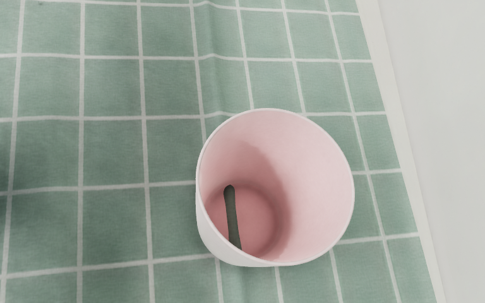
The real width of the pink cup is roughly 8 cm.
